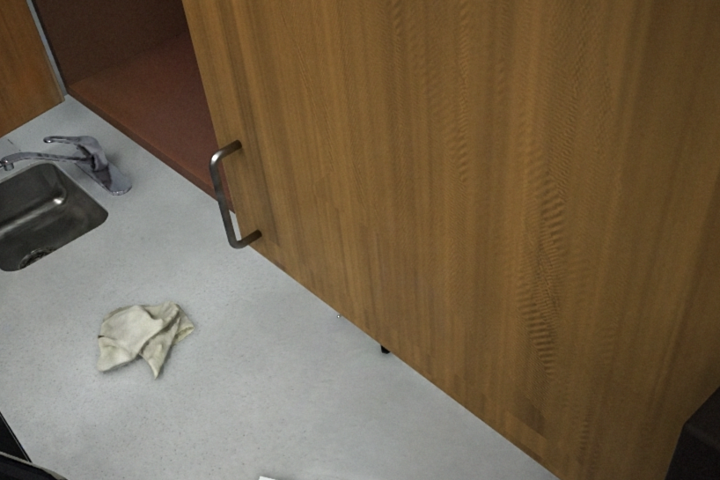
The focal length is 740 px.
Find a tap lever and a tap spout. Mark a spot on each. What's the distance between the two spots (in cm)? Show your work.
Tap lever: pixel (79, 142), depth ≈ 172.4 cm
Tap spout: pixel (98, 160), depth ≈ 177.3 cm
Difference in the image plane ≈ 4.8 cm
Depth difference = 177.3 − 172.4 = 4.9 cm
Distance = √(difference in the image plane² + depth difference²) = √(4.8² + 4.9²) = 6.9 cm
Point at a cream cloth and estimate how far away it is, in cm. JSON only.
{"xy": [154, 324], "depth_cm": 133.5}
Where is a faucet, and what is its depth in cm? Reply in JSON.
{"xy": [114, 177], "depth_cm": 176.4}
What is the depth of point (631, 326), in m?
0.381
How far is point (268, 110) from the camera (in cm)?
57.1
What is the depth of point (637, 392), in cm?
40.3
